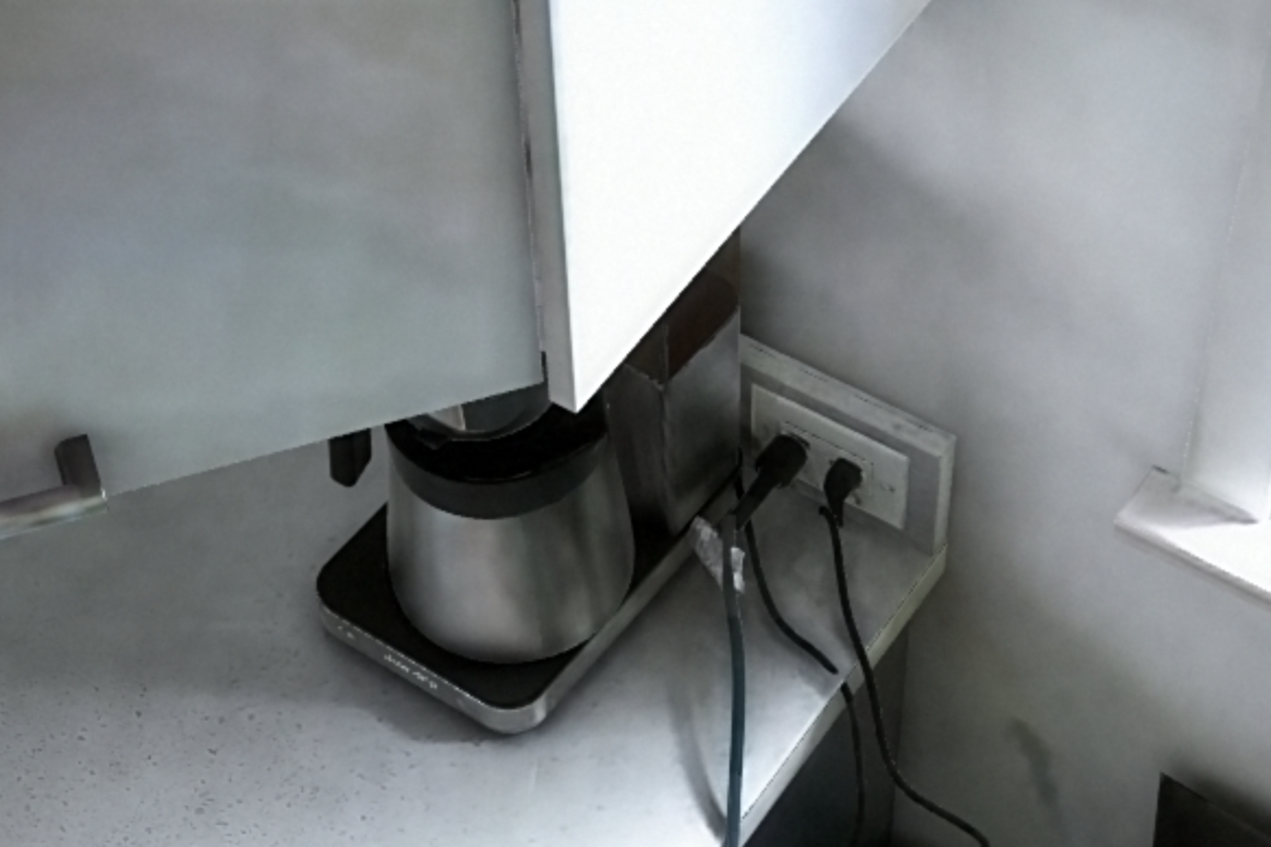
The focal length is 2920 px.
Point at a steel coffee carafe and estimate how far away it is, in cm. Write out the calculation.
Pixel: (466, 546)
Edges: (389, 554), (628, 510)
Size in the image = √((628 − 389)² + (554 − 510)²) = 243 px
Physical size ≈ 14.9 cm
Distance from the camera = focal length × physical size ÷ size in the image = 2920 × 14.9 ÷ 243 = 179.0 cm
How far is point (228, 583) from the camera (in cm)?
189.4
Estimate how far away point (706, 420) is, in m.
1.832
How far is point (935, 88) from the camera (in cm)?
163.1
